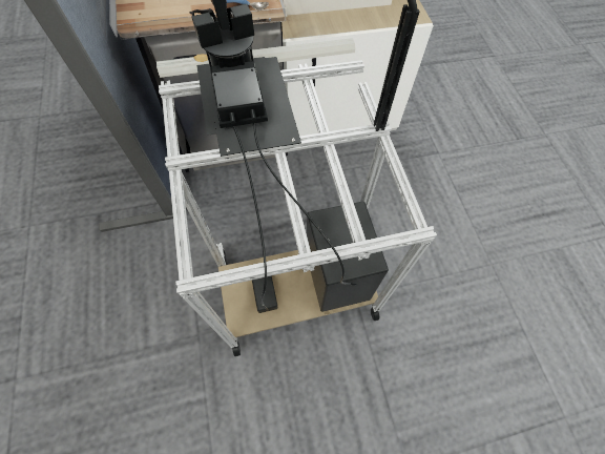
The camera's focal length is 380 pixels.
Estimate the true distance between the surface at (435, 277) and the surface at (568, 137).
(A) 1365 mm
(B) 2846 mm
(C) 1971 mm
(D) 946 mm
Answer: (D) 946 mm
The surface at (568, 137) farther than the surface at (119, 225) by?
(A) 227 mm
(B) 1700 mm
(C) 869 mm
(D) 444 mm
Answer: (A) 227 mm
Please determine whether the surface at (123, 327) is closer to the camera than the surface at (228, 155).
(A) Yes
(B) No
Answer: (B) No
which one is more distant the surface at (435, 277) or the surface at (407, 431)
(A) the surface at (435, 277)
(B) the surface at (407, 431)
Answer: (A) the surface at (435, 277)
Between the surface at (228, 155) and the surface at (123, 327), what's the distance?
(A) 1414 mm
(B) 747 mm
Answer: (B) 747 mm
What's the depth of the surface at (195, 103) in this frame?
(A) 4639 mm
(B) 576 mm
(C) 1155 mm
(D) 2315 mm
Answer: (C) 1155 mm
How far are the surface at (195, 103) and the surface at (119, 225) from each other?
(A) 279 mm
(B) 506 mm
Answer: (B) 506 mm
